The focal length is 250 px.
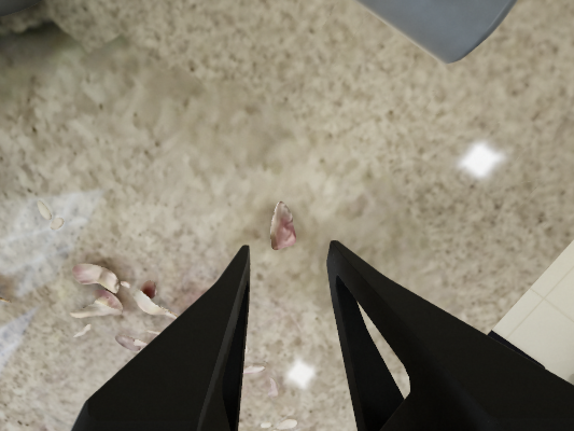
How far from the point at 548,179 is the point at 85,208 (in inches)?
10.23

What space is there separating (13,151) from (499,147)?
26.4cm

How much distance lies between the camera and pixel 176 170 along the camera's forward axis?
134mm

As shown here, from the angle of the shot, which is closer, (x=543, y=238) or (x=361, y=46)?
(x=361, y=46)

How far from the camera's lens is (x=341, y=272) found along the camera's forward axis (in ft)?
0.307

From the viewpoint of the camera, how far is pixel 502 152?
0.492ft

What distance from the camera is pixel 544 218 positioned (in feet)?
0.522

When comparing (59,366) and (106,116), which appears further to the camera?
(59,366)

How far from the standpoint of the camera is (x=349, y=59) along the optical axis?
0.438 feet

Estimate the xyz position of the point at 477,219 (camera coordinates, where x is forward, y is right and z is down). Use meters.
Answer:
(0.155, 0.107, 0.002)

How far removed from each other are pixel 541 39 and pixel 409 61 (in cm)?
6.7

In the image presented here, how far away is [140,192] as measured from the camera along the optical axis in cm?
13.4

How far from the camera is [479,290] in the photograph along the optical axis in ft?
0.536

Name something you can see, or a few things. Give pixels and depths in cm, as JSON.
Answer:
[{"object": "curled garlic peel", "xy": [112, 303], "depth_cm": 13.8}, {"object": "pale garlic peel", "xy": [142, 304], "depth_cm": 13.0}]

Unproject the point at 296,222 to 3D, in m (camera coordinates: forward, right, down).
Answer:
(0.145, 0.004, 0.004)

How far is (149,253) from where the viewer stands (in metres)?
0.140

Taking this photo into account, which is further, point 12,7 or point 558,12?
point 558,12

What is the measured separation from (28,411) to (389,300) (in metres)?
0.236
